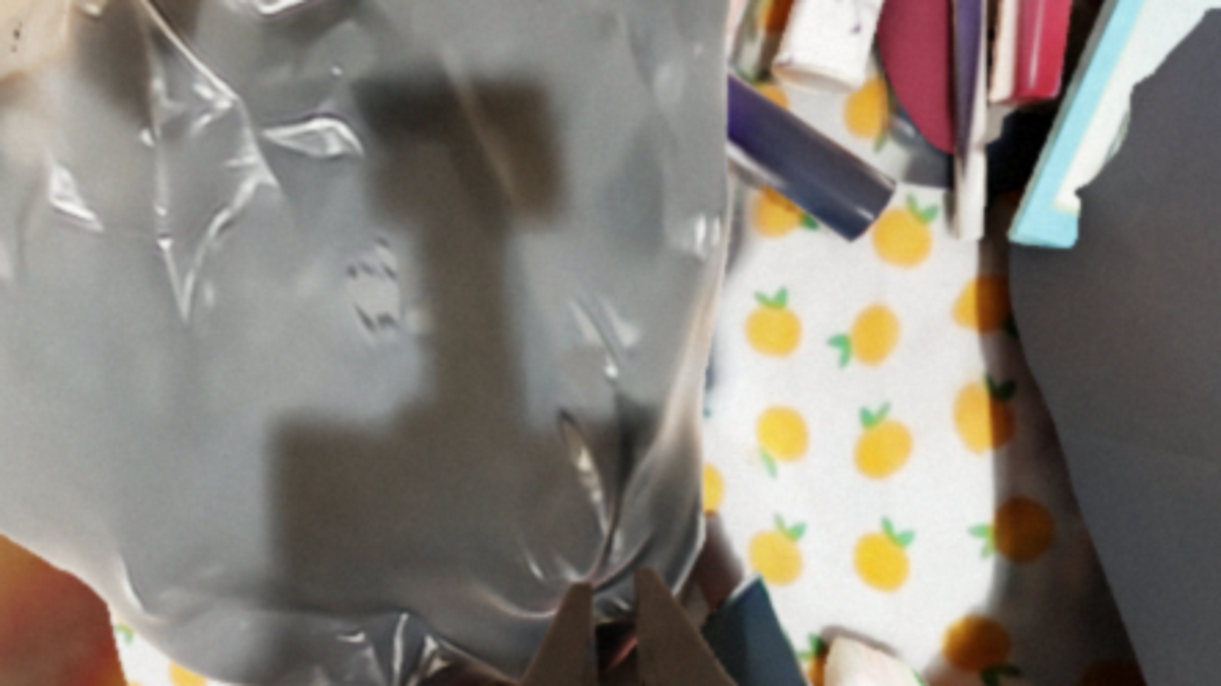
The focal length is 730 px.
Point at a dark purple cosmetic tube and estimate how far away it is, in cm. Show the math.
Location: (855, 199)
Edge pixels: (774, 189), (815, 127)
Size in the image = √((815 − 774)² + (189 − 127)²) = 74 px
Real size ≈ 2.1 cm
Distance = focal length × real size ÷ size in the image = 730 × 2.1 ÷ 74 = 20.7 cm
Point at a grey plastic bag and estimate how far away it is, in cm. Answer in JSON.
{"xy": [299, 298], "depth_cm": 20.0}
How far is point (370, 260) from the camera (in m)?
0.196
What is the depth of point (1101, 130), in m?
0.184
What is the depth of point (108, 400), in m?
0.191
